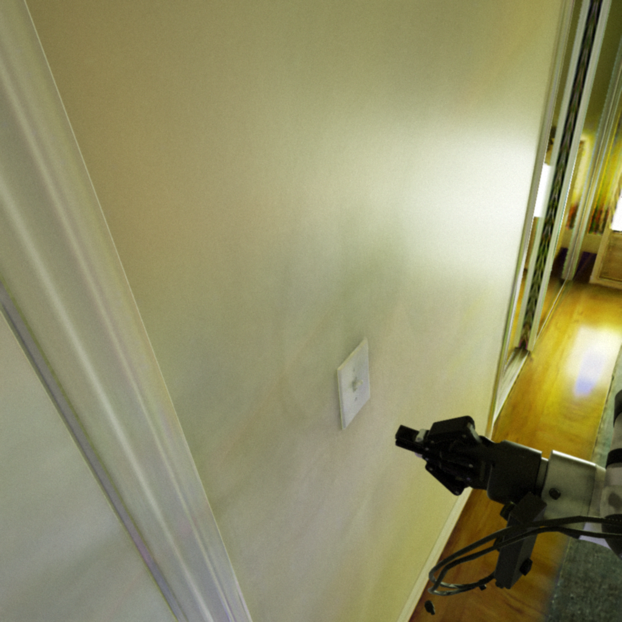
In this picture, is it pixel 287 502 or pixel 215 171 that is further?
pixel 287 502

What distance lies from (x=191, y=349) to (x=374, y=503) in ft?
2.337

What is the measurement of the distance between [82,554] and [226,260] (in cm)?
26.4

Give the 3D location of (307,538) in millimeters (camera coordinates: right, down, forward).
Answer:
(-6, 351, 749)

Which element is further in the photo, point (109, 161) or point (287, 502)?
point (287, 502)

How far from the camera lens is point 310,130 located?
474 mm

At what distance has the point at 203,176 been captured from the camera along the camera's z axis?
1.242ft

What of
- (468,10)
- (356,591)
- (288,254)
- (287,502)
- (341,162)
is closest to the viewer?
(288,254)

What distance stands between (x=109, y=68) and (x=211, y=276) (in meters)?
0.174

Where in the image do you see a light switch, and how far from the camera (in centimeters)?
(347, 374), 69.3 centimeters

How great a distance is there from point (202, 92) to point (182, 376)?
0.229m

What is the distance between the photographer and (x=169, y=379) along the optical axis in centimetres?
40.9

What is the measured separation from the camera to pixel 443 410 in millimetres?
1261

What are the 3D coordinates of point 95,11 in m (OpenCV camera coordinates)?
(-0.124, -0.172, 0.278)

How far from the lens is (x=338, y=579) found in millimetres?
931

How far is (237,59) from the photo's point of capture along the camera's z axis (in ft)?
1.228

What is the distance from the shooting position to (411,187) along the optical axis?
709mm

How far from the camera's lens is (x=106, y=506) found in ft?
1.283
